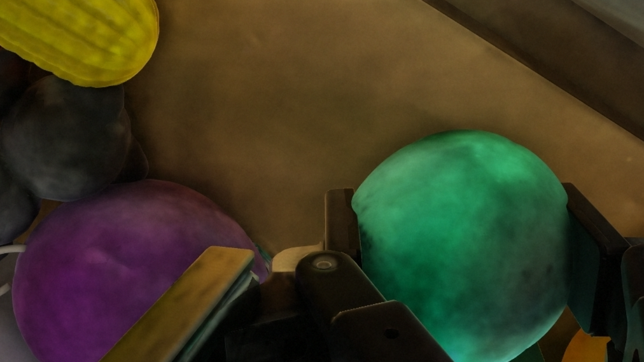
the depth at the spot at [100, 119] (cm)? A rough figure will do. -> 16 cm
From this vantage point, how far off is the spot at [337, 77] (cm)? A rough figure will do. -> 18 cm
The spot at [310, 84] — depth (cm)? A rough figure will do. -> 18 cm
Which is at less depth: the spot at [144, 219] or the spot at [355, 286]? -> The spot at [355, 286]
Verify: the spot at [581, 334] has smaller depth from the camera than the spot at [426, 217]. Yes or no? -> No
